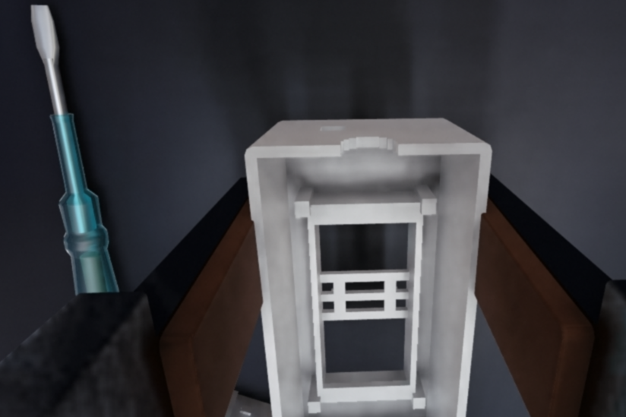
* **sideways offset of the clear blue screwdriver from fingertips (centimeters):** left by 7.8
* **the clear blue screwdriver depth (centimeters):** 11.6
